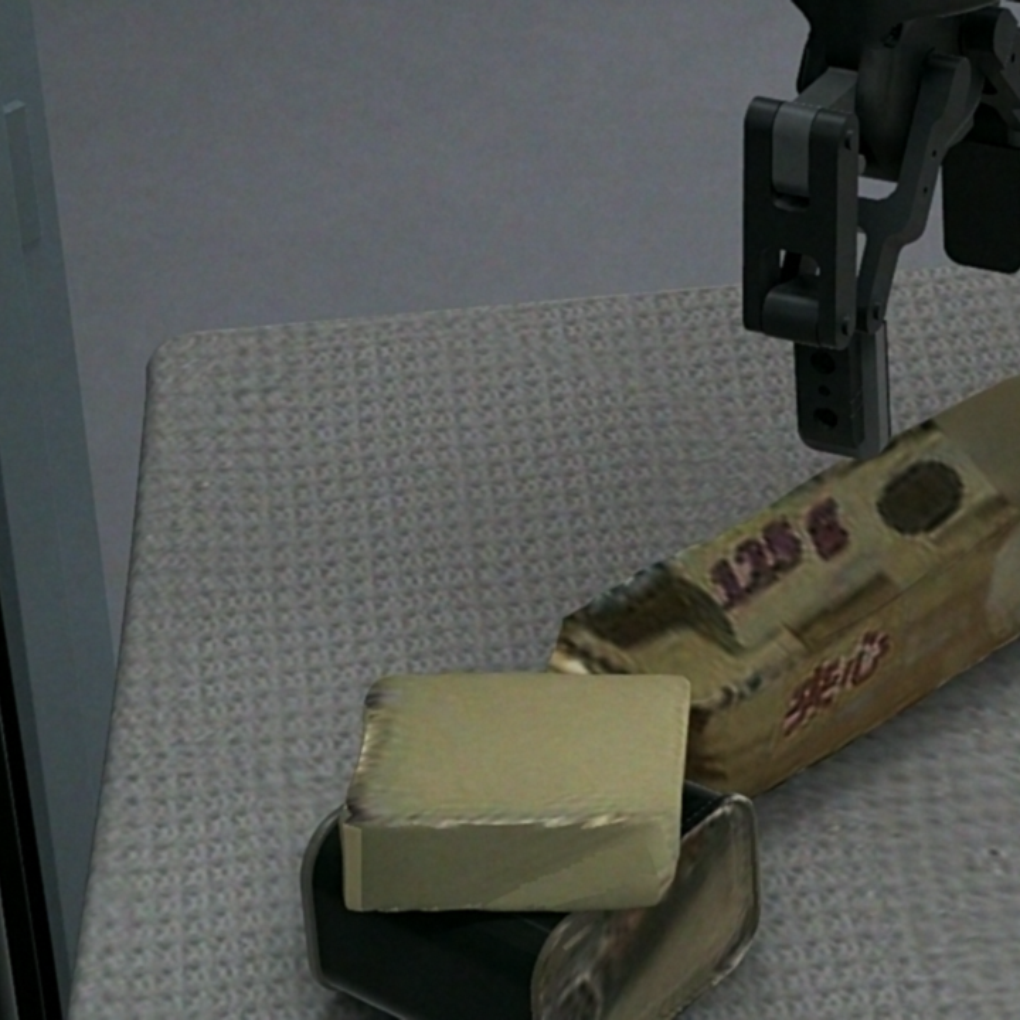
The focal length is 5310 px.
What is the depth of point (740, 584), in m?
1.504
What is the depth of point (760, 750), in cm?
148.0
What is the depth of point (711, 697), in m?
1.459
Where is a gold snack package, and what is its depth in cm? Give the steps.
Position in the image: (921, 543)
Edges: (809, 480), (930, 693)
Size in pixels = √((930 − 809)² + (693 − 480)²) = 245 px
True size ≈ 7.2 cm
Depth = focal length × true size / size in pixels = 5310 × 7.2 / 245 = 156.0 cm
